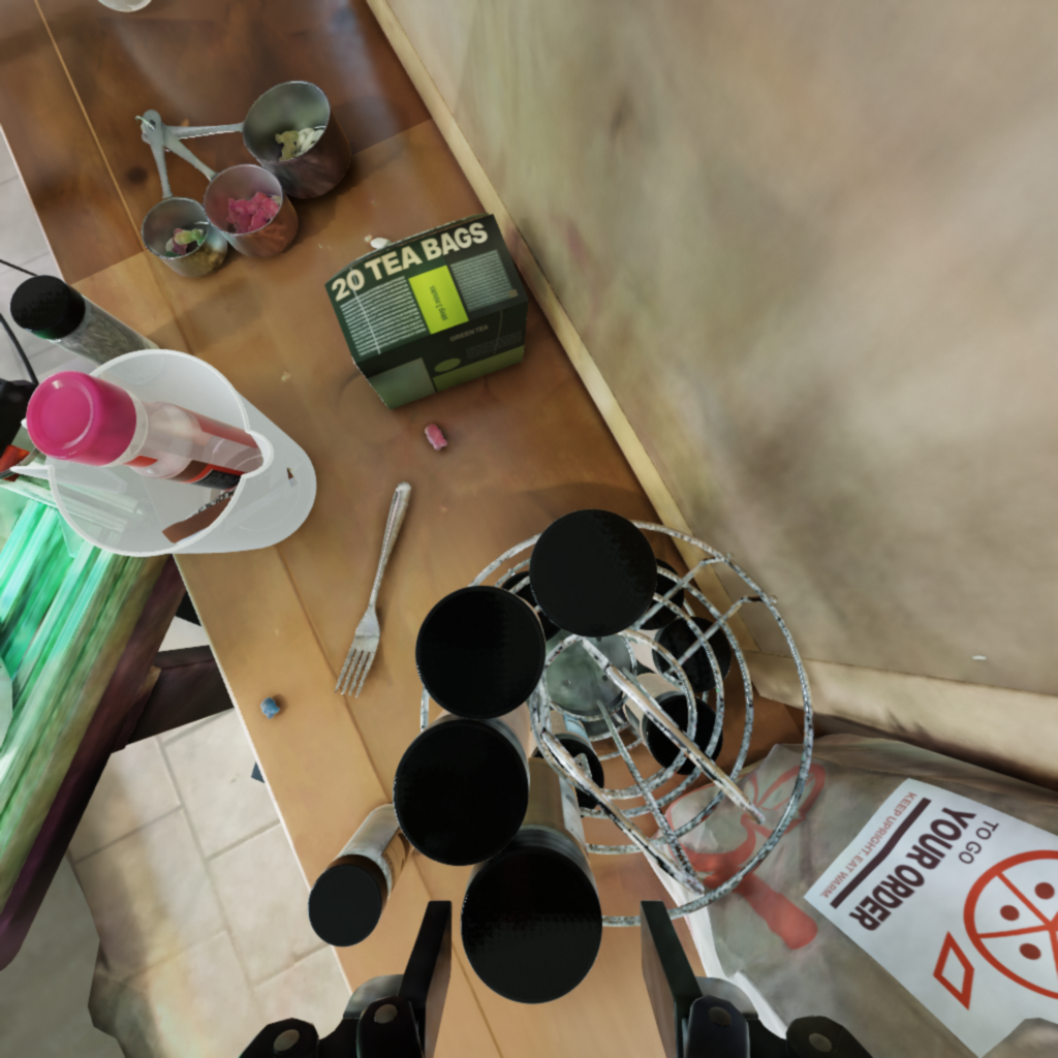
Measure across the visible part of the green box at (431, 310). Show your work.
Actual size: about 13.5 cm
Opposite edges: (347, 343), (519, 278)
Size in the image = sqrt((519 - 347)^2 + (343 - 278)^2) = 184 px
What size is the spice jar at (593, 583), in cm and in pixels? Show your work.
Actual size: about 4.4 cm
Opposite edges: (593, 509), (593, 637)
Size in the image = 637 - 509 = 128 px
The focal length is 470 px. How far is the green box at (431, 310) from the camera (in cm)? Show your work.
Distance = focal length * actual size / size in the image = 470 * 13.5 / 184 = 34.5 cm
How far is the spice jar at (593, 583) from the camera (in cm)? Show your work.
Distance = focal length * actual size / size in the image = 470 * 4.4 / 128 = 16.2 cm
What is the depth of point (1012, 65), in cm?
10.3
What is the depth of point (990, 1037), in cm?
12.4
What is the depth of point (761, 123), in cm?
16.0
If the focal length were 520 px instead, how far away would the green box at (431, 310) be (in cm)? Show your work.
Distance = focal length * actual size / size in the image = 520 * 13.5 / 184 = 38.2 cm
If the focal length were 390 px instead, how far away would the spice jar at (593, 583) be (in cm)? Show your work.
Distance = focal length * actual size / size in the image = 390 * 4.4 / 128 = 13.4 cm
